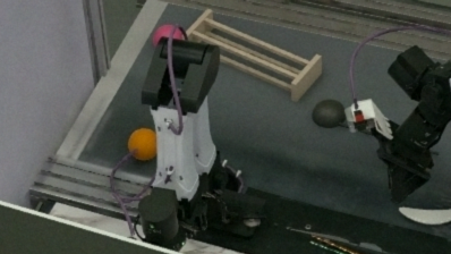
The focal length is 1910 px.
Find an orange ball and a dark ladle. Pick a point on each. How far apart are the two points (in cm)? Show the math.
Orange ball: at (147, 152), depth ≈ 335.0 cm
Dark ladle: at (337, 115), depth ≈ 338.9 cm
Gap in the image plane ≈ 34.2 cm
Depth gap = 338.9 - 335.0 = 3.9 cm
Distance = √(gap in the image plane² + depth gap²) = √(34.2² + 3.9²) = 34.4 cm
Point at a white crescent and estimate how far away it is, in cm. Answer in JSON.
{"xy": [439, 214], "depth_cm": 323.4}
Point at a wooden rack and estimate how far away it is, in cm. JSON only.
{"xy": [303, 76], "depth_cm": 342.3}
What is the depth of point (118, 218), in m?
3.320
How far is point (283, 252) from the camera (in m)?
3.224
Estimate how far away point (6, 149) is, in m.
3.232
